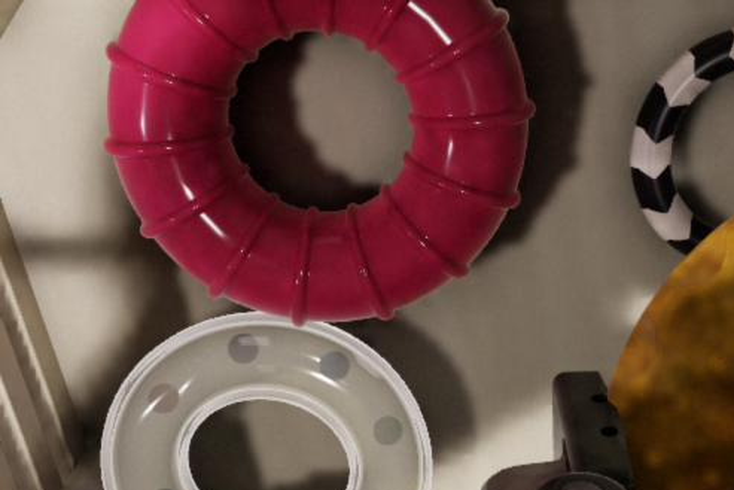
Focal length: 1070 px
How far is the pinkish-red ring at (167, 60) laterally from where the fingertips are?
left: 9.2 cm

If we only count the gripper's forward direction, how far is the pinkish-red ring at (167, 60) from the fingertips?
7.5 cm

Teleop check: in the wrist view, should I jog up or down to line up with the pinkish-red ring at (167, 60), and how far?
up: 4.9 cm

